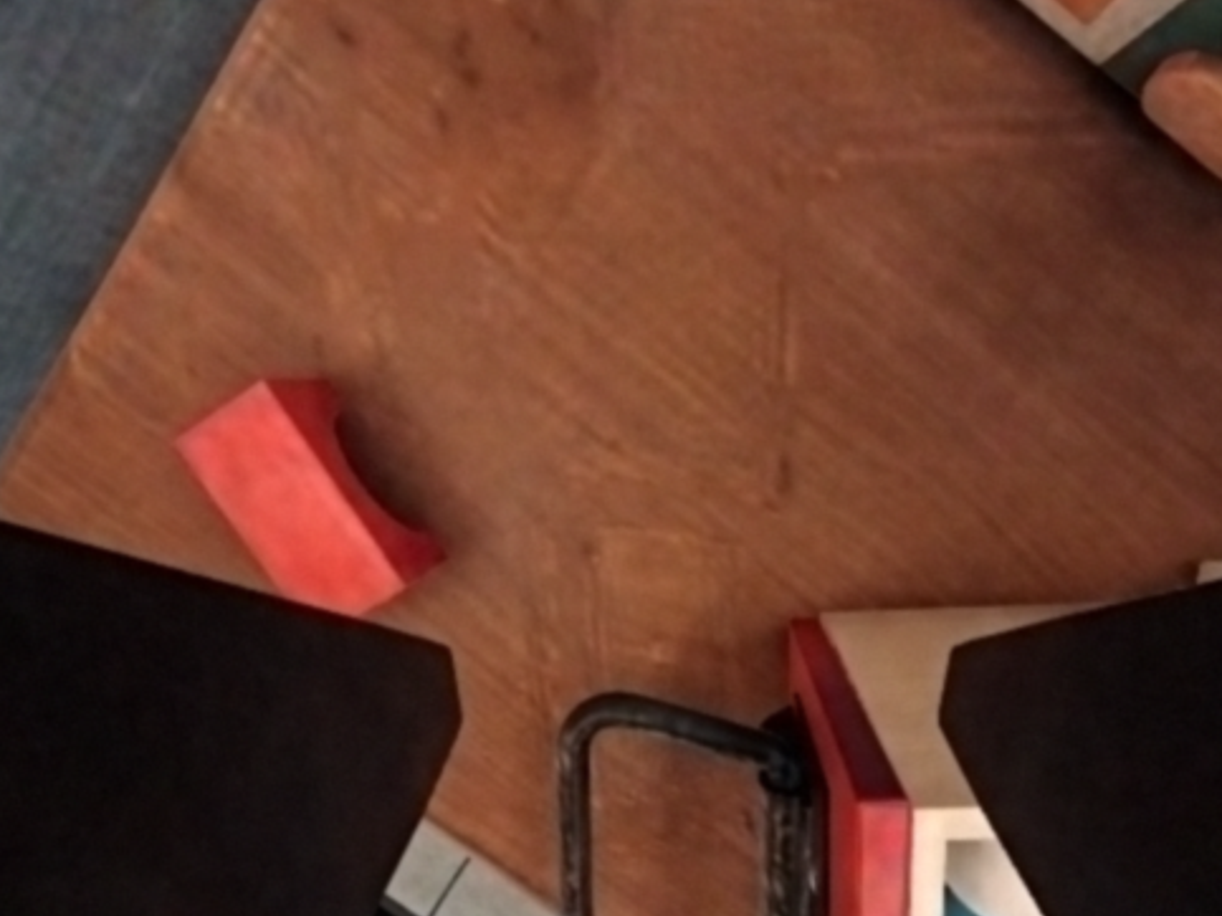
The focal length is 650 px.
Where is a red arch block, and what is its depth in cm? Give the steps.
Location: (279, 517)
Edge pixels: (238, 394), (381, 604)
Span in the image = sqrt((381 - 238)^2 + (604 - 394)^2) = 254 px
True span ≈ 6.0 cm
Distance from the camera = focal length * true span / span in the image = 650 * 6.0 / 254 = 15.4 cm
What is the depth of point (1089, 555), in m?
0.18
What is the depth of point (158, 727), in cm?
3.5
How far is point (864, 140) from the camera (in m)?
0.17
